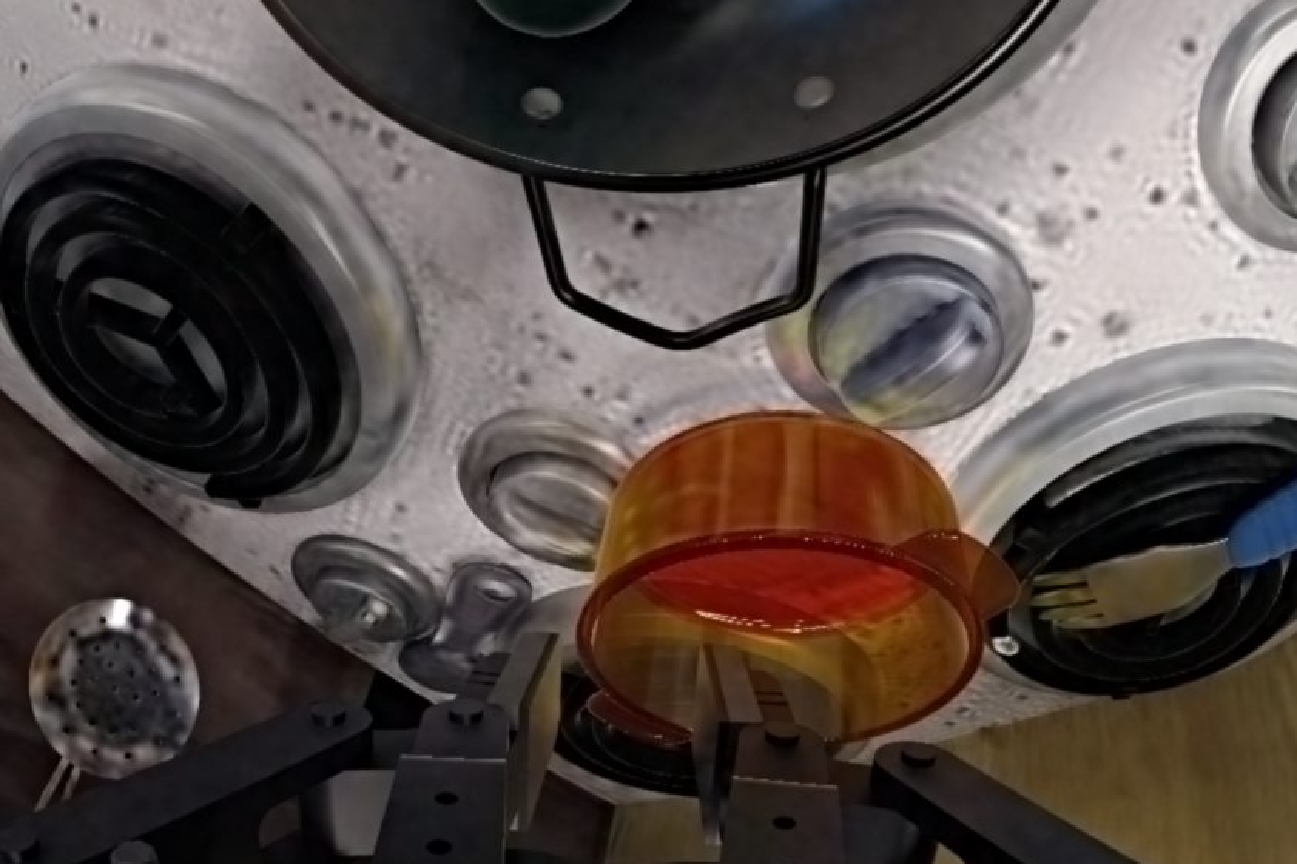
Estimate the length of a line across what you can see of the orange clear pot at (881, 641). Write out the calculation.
True size ≈ 8.1 cm
Edges: (593, 576), (1017, 580)
Size in pixels = √((1017 - 593)² + (580 - 576)²) = 424 px
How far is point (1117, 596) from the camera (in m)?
0.167
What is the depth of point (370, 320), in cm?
16.4
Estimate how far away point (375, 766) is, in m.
0.100
